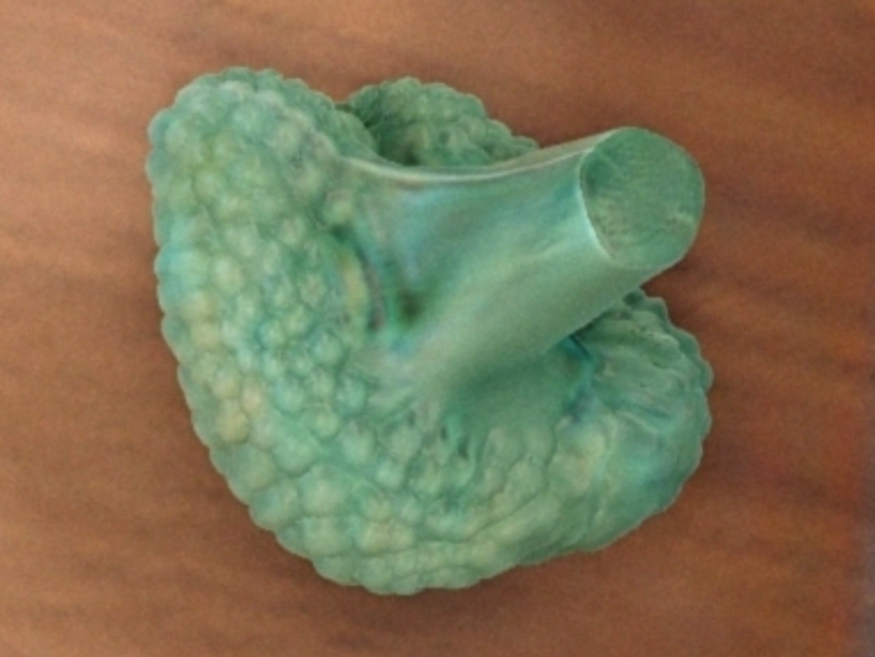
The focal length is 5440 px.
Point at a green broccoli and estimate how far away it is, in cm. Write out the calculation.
Location: (376, 367)
Edge pixels: (420, 83), (444, 587)
Size in pixels = √((444 − 420)² + (587 − 83)²) = 505 px
Real size ≈ 4.5 cm
Distance from the camera = focal length × real size / size in pixels = 5440 × 4.5 / 505 = 48.5 cm
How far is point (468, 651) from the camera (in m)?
0.487
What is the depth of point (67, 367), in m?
0.484
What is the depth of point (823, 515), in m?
0.503
